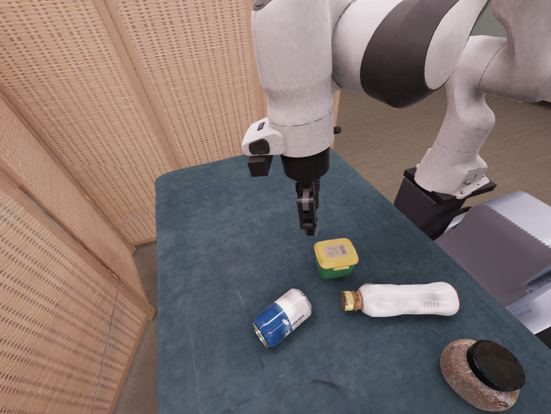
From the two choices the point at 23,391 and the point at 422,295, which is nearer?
the point at 422,295

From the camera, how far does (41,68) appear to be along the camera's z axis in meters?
0.884

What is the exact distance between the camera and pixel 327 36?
9.76 inches

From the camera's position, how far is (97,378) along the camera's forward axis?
0.900 m

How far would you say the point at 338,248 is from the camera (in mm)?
551

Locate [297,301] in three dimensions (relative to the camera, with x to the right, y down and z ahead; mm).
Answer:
(43, 187, 474)

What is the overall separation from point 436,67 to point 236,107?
3.707 feet

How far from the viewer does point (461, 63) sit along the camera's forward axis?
0.569 meters

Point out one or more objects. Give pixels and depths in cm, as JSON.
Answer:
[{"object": "white bottle", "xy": [388, 305], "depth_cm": 46.7}, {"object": "jar", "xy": [457, 361], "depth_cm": 38.3}]

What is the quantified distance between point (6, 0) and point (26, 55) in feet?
0.495

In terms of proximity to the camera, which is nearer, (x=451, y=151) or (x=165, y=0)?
(x=451, y=151)

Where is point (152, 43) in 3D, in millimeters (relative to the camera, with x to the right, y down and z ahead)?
(-484, -640, 935)

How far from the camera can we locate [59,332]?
0.764 meters

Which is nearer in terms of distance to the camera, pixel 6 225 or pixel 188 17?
pixel 6 225

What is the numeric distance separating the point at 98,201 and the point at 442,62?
1.559 m

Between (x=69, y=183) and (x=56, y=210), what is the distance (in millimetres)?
381

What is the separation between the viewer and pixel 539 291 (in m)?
0.693

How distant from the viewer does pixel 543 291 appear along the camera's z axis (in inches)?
28.58
